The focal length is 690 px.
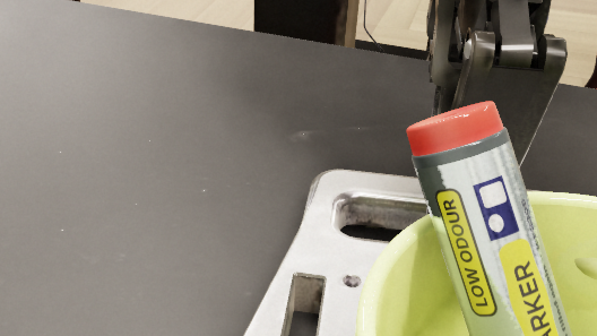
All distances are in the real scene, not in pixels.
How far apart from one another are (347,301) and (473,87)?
89mm

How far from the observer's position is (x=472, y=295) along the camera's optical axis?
127 millimetres

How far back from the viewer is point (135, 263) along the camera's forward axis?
11.47 inches

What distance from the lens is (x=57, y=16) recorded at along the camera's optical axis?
1.666ft

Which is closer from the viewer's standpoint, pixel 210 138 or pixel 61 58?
pixel 210 138

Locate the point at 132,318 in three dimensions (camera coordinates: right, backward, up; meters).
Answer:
(-0.065, -0.266, -0.059)

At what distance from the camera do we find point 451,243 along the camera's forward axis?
12.7 cm

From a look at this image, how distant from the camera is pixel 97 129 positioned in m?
0.38

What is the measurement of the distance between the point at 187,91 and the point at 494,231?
1.045ft

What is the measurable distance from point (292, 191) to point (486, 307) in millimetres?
216

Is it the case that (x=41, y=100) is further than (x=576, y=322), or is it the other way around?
(x=41, y=100)

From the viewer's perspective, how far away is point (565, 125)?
0.40 meters

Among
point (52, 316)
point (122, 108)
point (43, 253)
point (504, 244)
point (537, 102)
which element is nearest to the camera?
point (504, 244)

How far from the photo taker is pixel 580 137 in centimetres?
39.0

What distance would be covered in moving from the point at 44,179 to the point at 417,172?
0.26 meters

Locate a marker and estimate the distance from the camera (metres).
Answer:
(509, 300), 0.124 metres

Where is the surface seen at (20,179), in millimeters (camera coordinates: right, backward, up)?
(-140, -337, -6)

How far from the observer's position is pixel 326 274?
262 mm
